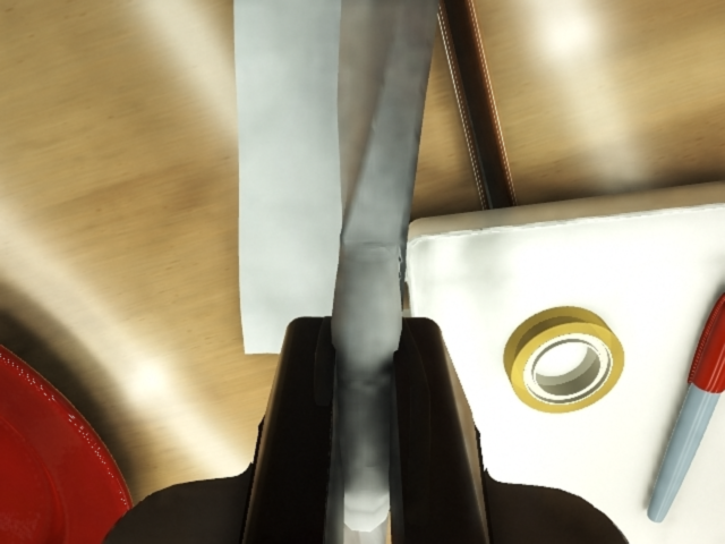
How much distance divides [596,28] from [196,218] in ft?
0.49

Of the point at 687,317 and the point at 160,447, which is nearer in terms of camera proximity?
the point at 687,317

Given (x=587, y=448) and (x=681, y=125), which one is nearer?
(x=681, y=125)

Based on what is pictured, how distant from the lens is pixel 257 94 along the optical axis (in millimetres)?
177

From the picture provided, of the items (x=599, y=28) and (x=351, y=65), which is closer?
(x=351, y=65)

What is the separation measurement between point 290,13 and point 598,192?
0.12 metres

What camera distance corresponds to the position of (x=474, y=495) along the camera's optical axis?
0.147 feet

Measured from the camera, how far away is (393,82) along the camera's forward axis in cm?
6.4

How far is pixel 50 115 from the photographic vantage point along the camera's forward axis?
0.589 ft

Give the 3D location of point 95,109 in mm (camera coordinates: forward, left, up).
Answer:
(179, 89, 54)

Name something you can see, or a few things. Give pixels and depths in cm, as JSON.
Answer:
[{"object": "marker", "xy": [675, 451], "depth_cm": 24.1}, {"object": "yellow tape roll", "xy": [542, 390], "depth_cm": 21.7}]

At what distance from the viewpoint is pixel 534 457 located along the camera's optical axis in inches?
9.92

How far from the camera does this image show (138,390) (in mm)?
233

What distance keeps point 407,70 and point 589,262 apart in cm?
16.6

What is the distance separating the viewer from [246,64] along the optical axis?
0.565 ft

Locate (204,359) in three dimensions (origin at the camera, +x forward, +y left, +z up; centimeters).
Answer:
(22.7, 6.7, -3.7)

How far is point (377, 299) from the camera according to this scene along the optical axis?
62mm

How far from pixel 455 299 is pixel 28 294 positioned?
0.550 feet
